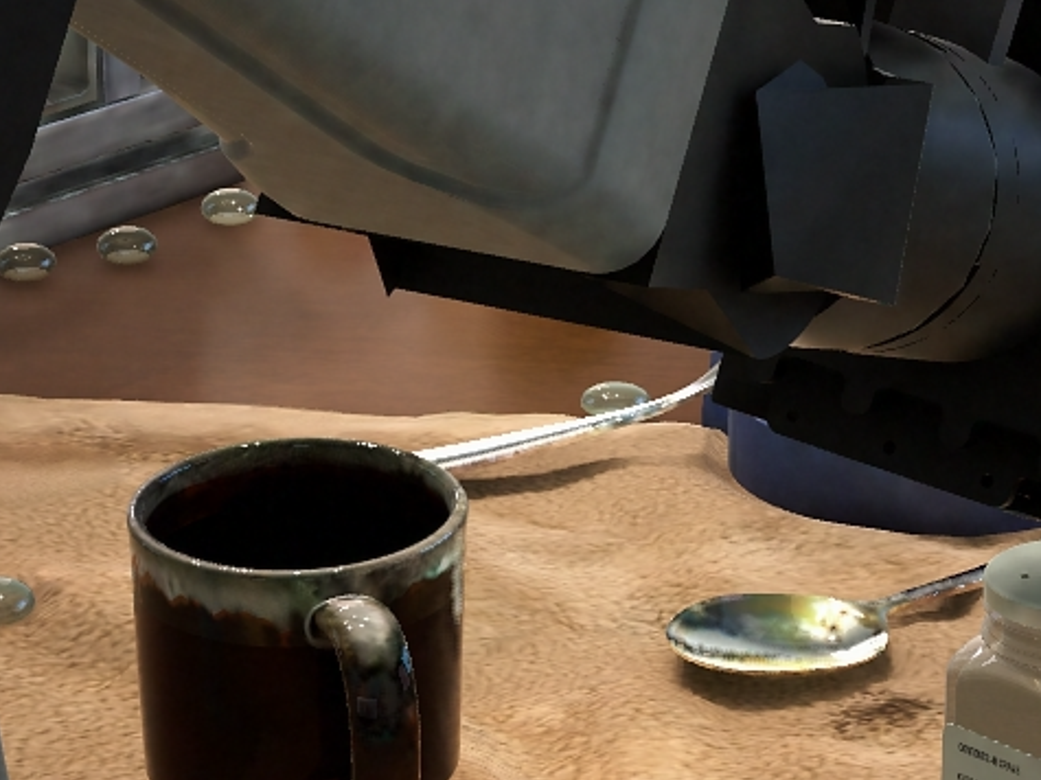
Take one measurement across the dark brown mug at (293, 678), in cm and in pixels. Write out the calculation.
Real span ≈ 7.0 cm
Opposite edges: (138, 678), (462, 678)
Span in pixels = 462 − 138 = 324 px
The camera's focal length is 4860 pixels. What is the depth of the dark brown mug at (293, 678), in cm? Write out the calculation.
Depth = focal length × real span / span in pixels = 4860 × 7.0 / 324 = 105.0 cm
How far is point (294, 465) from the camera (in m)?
1.085
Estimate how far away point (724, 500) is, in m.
1.261
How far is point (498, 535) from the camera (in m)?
1.250
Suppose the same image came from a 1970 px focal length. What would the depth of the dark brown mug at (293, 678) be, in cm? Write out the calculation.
Depth = focal length × real span / span in pixels = 1970 × 7.0 / 324 = 42.6 cm
